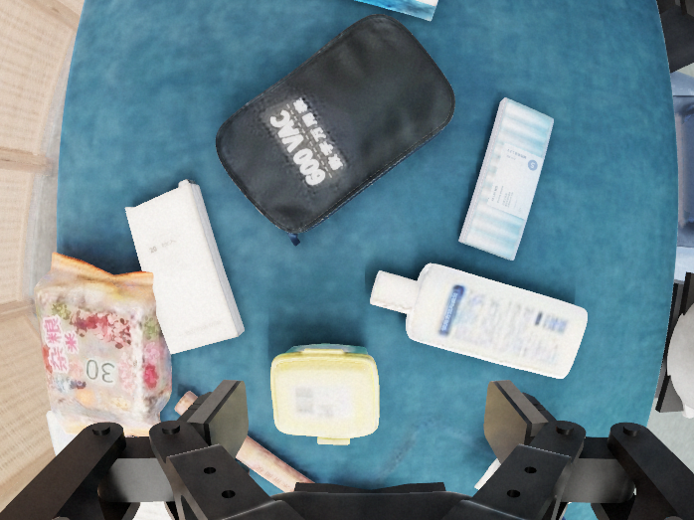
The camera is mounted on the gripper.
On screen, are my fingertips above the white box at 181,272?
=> no
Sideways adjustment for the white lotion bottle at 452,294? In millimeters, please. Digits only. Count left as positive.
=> -77
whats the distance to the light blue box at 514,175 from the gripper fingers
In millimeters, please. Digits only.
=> 287
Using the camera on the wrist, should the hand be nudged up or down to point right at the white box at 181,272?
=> up
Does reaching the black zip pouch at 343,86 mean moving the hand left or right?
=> left
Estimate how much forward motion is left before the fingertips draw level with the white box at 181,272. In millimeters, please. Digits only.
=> 220
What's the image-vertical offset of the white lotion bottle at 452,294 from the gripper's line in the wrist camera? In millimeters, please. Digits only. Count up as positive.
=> 5
